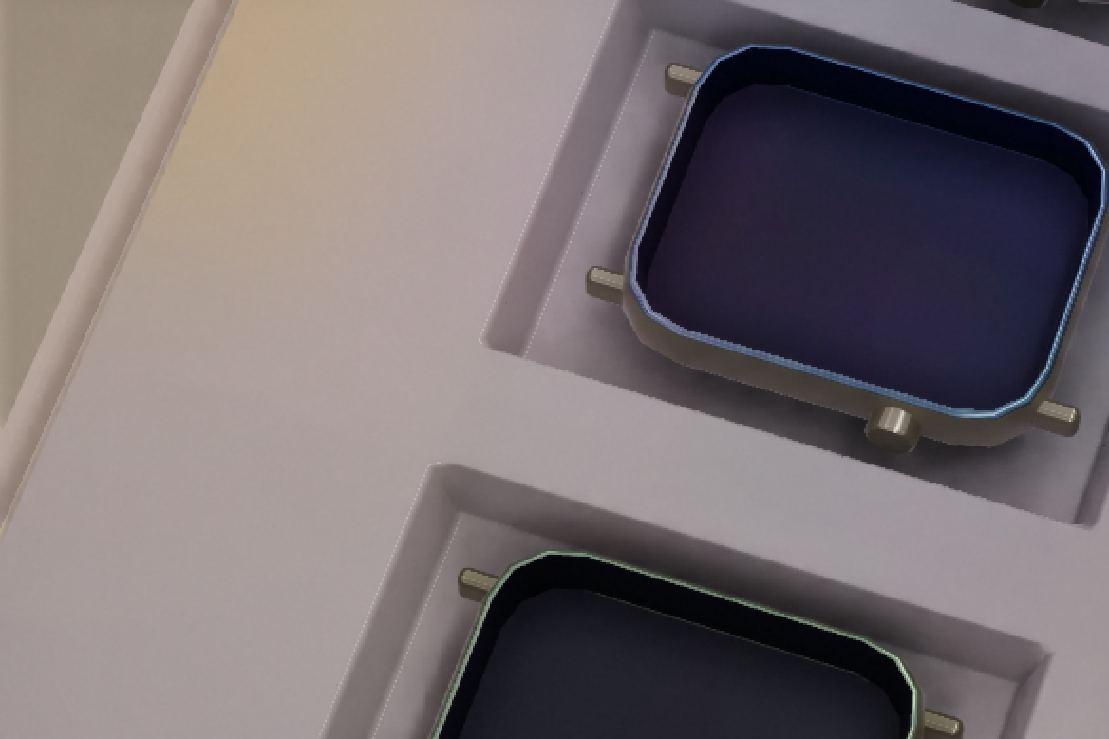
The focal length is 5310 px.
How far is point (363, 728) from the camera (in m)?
0.54
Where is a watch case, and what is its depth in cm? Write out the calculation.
Position in the image: (817, 175)
Endpoints: (655, 180), (1078, 322)
Size in pixels = sqrt((1078 - 655)^2 + (322 - 180)^2) = 446 px
Real size ≈ 4.7 cm
Distance = focal length * real size / size in pixels = 5310 * 4.7 / 446 = 56.0 cm
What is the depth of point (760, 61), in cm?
56.9
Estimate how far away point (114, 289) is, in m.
0.56
